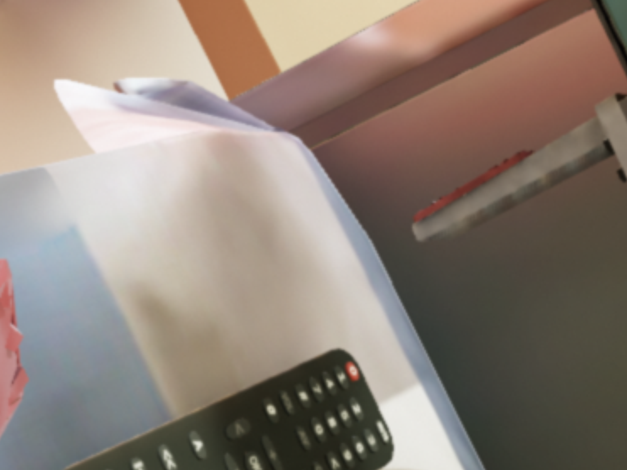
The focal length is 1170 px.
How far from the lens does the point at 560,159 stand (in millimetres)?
297

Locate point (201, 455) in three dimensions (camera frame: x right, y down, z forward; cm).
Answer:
(-3.7, 7.4, 39.5)

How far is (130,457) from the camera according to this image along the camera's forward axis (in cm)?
36.7

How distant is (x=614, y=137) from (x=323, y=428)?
0.226 metres

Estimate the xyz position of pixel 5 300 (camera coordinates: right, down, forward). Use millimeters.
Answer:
(-32, 7, 124)

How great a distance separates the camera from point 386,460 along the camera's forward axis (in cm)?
49.8

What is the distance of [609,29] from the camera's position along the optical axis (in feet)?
0.925

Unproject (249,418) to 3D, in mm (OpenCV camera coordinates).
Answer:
(-23, 67, 429)

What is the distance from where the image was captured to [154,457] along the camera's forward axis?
376 mm

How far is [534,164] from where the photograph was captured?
0.302 m

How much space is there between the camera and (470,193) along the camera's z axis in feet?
1.032

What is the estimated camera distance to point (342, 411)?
484mm

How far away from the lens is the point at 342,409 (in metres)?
0.484
